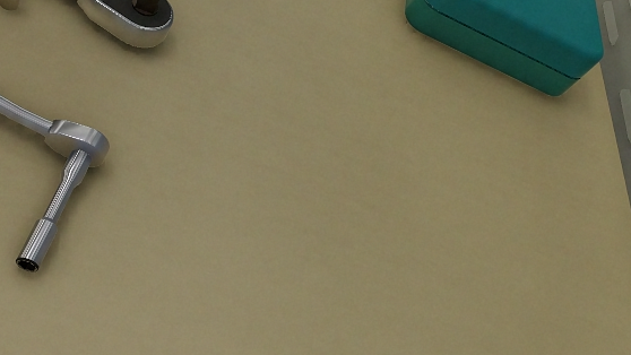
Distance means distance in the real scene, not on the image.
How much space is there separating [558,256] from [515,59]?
17.4cm

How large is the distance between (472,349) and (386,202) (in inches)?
4.20

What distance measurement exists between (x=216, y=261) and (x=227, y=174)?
62 mm

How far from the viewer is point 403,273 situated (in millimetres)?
508

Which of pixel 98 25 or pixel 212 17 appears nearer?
pixel 98 25

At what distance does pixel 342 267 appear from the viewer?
0.49 metres

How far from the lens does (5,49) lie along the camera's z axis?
0.46 metres

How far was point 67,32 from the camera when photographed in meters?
0.49

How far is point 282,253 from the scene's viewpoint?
1.551 ft

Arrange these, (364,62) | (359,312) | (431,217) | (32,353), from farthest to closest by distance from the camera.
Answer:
1. (364,62)
2. (431,217)
3. (359,312)
4. (32,353)

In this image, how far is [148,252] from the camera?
43.1cm

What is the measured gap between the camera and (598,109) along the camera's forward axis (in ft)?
2.36

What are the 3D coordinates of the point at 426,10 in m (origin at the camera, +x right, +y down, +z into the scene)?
(0.090, -0.135, 0.641)

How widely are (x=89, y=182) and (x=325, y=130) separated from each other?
0.17m

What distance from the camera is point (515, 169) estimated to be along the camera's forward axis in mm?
618

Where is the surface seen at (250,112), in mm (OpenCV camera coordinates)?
(-43, -43, 523)

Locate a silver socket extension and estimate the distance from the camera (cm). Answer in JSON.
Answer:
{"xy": [68, 174], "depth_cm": 41.6}

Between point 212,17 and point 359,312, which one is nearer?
point 359,312
